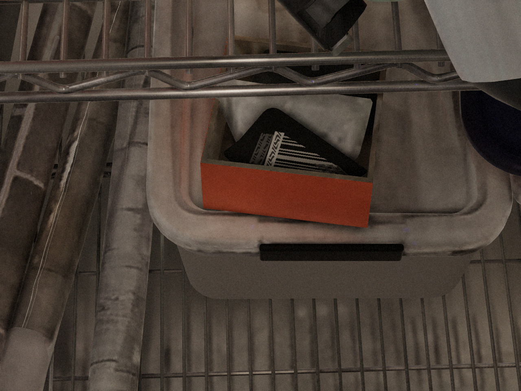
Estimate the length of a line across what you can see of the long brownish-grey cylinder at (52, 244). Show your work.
Actual size ≈ 4.3 cm
Edge pixels: (35, 239), (81, 252)
Size in pixels = √((81 − 35)² + (252 − 239)²) = 48 px
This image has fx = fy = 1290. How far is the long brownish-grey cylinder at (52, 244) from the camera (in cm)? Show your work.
Distance from the camera = focal length × actual size ÷ size in pixels = 1290 × 4.3 ÷ 48 = 115.6 cm
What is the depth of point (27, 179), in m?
1.187
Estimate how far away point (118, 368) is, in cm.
111.4
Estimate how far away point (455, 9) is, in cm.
26.9
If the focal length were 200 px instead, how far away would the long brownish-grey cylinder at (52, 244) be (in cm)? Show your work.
Distance from the camera = focal length × actual size ÷ size in pixels = 200 × 4.3 ÷ 48 = 17.9 cm
